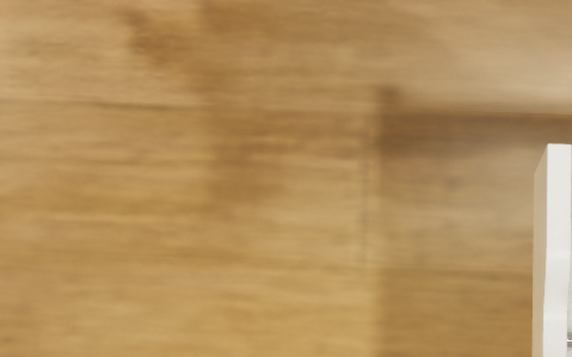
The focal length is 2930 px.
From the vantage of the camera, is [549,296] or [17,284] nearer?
[549,296]

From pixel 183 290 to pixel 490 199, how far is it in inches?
11.07

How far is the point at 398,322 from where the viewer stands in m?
2.556

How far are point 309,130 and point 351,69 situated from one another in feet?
0.218

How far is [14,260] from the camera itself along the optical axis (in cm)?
256.4

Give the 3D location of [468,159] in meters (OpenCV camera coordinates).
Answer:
(0.161, -0.017, 2.585)

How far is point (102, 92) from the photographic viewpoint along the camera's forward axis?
2.593 metres

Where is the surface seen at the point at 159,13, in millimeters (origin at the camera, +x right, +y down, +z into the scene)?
(-112, -146, 2607)

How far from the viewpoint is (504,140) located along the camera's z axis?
258.8 centimetres

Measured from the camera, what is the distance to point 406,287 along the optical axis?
256.2 centimetres

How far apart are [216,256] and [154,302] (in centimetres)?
6.8

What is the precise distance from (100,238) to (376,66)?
0.288 meters

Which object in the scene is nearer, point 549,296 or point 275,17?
point 549,296

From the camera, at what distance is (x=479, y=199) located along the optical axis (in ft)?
8.457

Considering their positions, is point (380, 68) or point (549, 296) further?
point (380, 68)

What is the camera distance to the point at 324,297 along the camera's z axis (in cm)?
256.0

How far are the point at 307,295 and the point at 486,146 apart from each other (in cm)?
20.7

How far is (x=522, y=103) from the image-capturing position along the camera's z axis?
259.5cm

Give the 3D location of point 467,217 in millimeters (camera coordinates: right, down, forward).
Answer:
(159, 35, 2575)

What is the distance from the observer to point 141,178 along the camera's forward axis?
8.460 feet

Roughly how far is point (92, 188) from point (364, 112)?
0.249m
